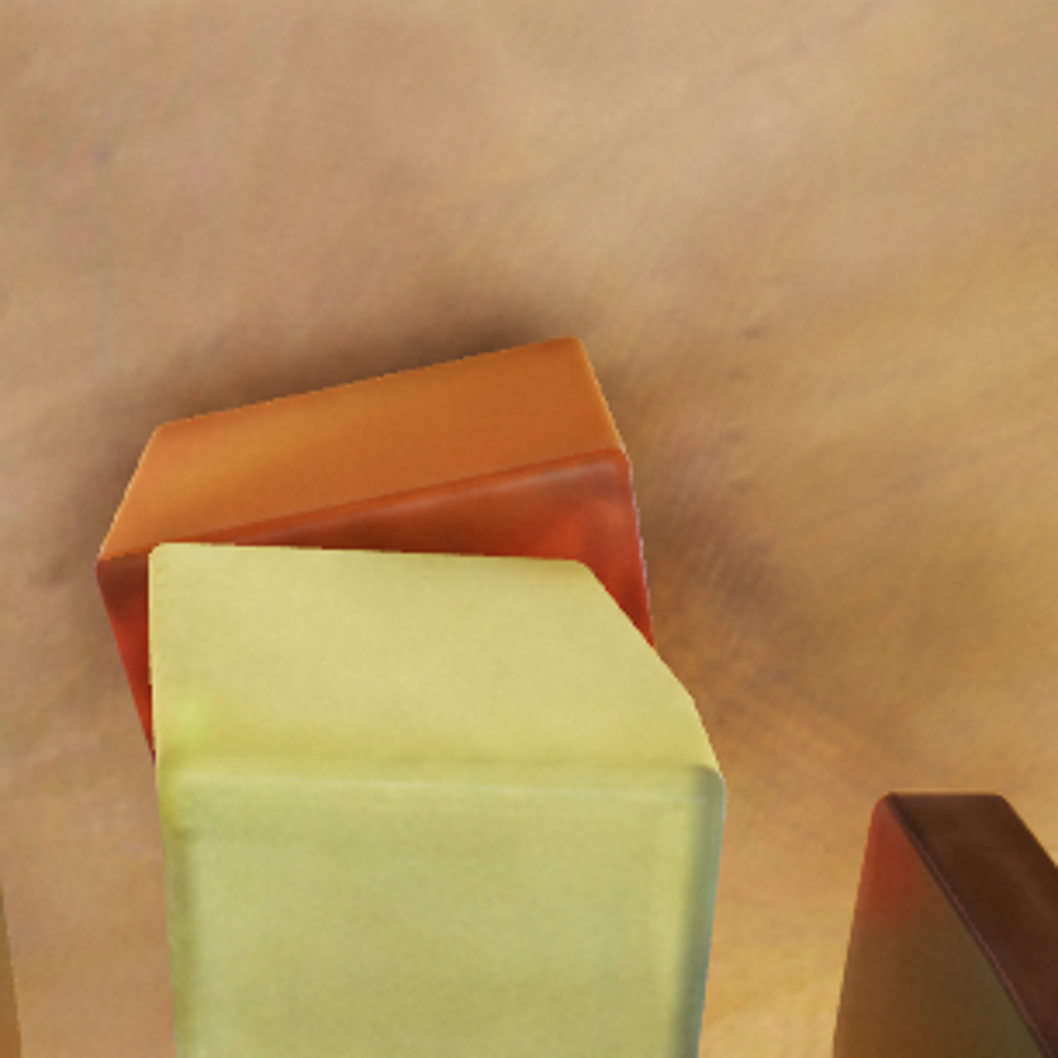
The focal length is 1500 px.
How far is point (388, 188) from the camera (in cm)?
11.8
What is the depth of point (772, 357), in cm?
12.4
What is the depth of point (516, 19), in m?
0.113
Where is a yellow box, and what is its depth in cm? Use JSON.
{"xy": [430, 769], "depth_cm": 7.4}
